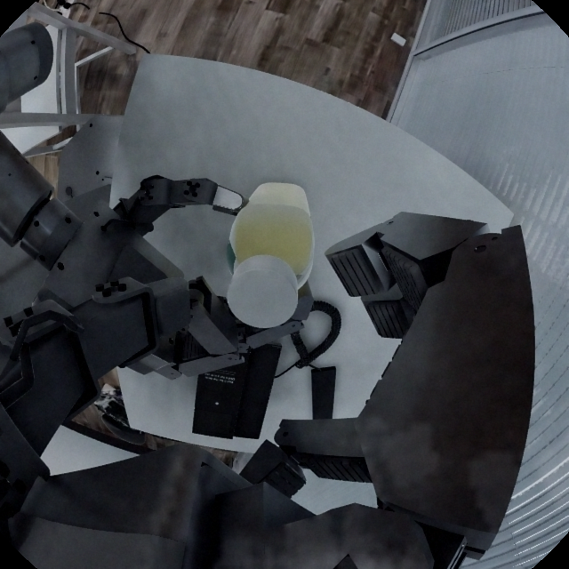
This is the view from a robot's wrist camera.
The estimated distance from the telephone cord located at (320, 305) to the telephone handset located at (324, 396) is 0.232 metres.
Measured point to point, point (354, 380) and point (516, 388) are 0.513 metres apart.
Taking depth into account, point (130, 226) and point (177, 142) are 0.136 metres apart.
